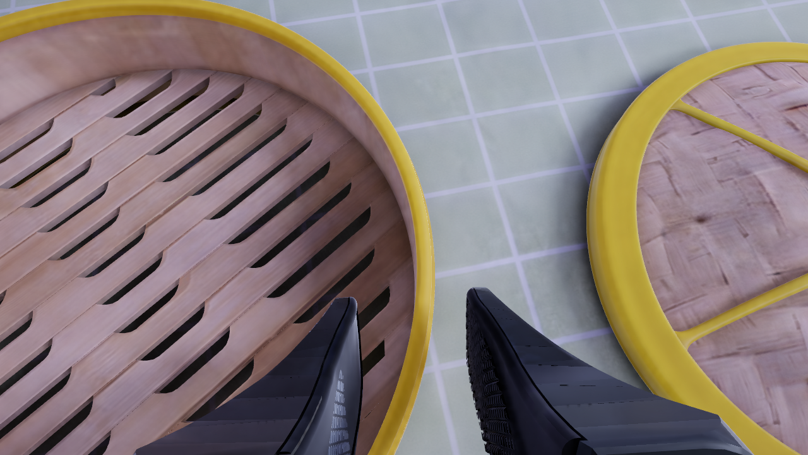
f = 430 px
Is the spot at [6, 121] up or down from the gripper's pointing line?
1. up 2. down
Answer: 1
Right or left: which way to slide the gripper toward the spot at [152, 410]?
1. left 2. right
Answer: 1
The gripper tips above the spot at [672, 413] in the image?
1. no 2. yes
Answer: 2
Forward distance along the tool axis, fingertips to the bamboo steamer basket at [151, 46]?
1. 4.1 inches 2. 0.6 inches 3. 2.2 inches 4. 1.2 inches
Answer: 1
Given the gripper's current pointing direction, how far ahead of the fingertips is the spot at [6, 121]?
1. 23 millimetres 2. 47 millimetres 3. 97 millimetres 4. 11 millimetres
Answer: 3
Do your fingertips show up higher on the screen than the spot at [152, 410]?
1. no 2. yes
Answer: 2
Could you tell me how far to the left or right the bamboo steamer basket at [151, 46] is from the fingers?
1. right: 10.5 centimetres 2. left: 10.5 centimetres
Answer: 2
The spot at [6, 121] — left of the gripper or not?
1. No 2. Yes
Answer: 2
